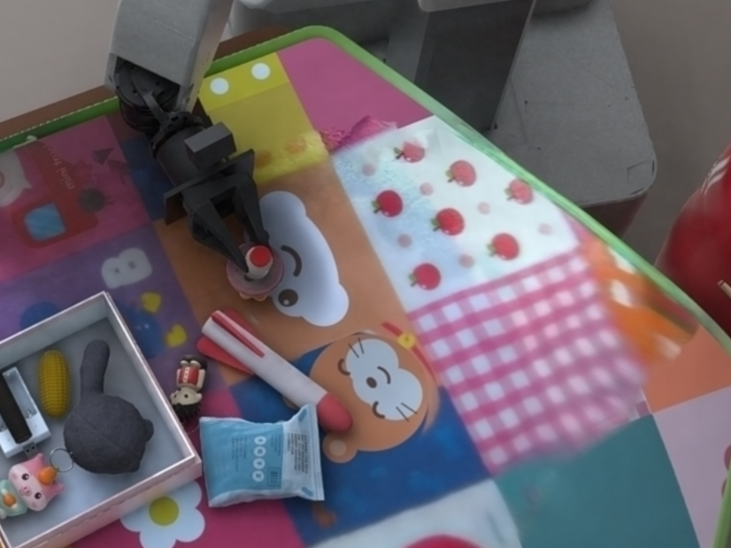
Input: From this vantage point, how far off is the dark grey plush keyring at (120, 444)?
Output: Approx. 159 cm.
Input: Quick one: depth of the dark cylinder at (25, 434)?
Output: Approx. 161 cm.
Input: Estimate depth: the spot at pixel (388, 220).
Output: Approx. 178 cm.
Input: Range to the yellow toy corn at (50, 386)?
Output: Approx. 164 cm.
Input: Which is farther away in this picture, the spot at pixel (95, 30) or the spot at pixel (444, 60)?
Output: The spot at pixel (95, 30).
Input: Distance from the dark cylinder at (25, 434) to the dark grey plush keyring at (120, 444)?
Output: Approx. 10 cm.
